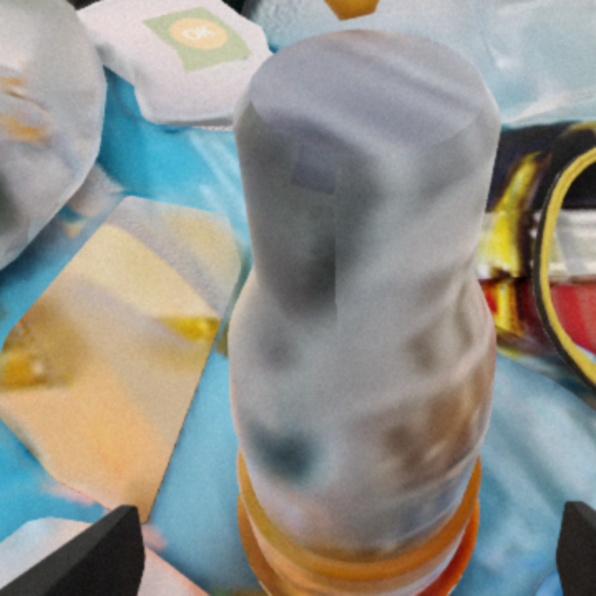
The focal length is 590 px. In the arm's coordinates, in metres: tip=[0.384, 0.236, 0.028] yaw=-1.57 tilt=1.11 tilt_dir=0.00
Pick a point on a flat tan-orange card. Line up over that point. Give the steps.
Flat tan-orange card: pixel (140, 352)
Spot straight below the gripper: (348, 535)
Offset right in the picture: about -0.063 m
Offset up in the picture: about 0.061 m
Picture right, in the arm's axes = (cos(yaw), sin(yaw)) = (cos(-1.57), sin(-1.57)) = (0.001, -1.000)
Picture up, in the arm's axes = (-sin(yaw), cos(yaw)) = (1.000, 0.001)
Move = offset right * picture right + offset up * picture up = -0.063 * (0.001, -1.000) + 0.061 * (1.000, 0.001) = (0.061, 0.063) m
Goal = tip + move = (0.384, 0.236) + (0.061, 0.063) = (0.445, 0.299) m
Distance to move = sqrt(0.061^2 + 0.063^2) = 0.088 m
Lined up before moving (within 0.02 m)? 0.088 >= 0.02, so no
